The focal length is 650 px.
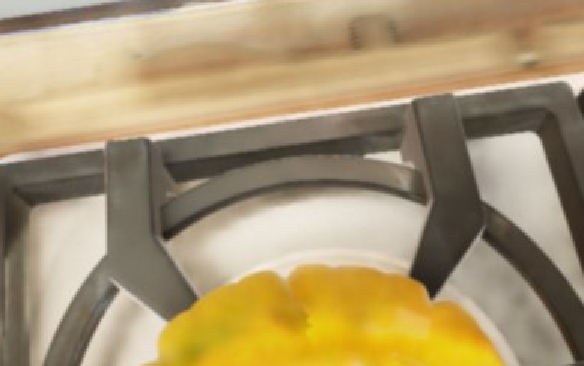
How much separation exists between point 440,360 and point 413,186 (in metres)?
0.056

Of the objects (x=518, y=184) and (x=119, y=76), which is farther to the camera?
(x=119, y=76)

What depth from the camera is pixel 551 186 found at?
0.149 metres

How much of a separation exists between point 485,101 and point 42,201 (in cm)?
10.4

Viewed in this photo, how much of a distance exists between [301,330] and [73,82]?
120mm

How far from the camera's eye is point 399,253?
145mm

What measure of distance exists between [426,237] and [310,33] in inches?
3.10

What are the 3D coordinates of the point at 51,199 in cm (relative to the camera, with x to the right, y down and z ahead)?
(-5.5, 0.4, 15.1)

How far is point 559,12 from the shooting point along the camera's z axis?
180 millimetres

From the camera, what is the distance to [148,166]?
5.23 inches

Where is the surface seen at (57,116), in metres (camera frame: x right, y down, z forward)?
(-0.062, -0.018, 0.174)

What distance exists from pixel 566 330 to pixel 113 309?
0.094 metres

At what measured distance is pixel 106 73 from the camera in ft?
0.586

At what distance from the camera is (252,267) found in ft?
0.476

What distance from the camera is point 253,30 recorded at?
182 mm

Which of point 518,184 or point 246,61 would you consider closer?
point 518,184

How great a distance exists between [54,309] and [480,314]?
0.092 m

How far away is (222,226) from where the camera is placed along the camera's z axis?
149 mm

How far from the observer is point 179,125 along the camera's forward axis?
0.564ft

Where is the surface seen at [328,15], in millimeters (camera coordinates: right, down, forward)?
(11, -47, 183)

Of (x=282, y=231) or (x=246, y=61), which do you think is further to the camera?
(x=246, y=61)
